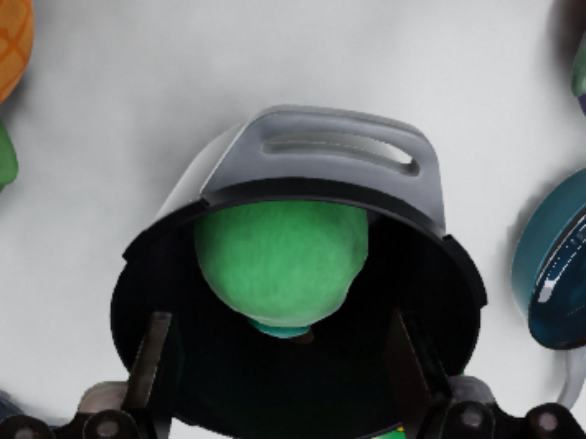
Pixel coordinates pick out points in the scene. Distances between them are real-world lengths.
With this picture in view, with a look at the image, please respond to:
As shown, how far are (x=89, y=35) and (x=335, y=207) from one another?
128 millimetres

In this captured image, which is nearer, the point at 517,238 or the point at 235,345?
the point at 235,345

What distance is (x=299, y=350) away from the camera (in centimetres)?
19.2

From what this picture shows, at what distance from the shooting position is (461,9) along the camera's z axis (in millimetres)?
156

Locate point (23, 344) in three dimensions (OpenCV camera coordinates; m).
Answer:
(-0.181, 0.091, 0.239)

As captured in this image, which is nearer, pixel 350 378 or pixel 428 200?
pixel 428 200

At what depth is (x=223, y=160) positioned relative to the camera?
9.7cm

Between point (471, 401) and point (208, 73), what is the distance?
15.1cm

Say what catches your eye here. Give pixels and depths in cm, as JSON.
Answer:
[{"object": "teal pan", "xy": [567, 200], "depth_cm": 18.1}]

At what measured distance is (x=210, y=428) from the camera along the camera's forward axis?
14.7 centimetres

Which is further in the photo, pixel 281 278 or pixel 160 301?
pixel 160 301

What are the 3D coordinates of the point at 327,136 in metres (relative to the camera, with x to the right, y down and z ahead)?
(0.011, -0.026, 0.131)

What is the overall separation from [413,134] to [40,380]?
30.4 centimetres

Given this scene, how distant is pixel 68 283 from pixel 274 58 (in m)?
0.17

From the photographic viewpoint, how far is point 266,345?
19.3cm

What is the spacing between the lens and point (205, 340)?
6.94 inches

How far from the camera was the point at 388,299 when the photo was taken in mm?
189

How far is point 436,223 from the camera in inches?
4.19
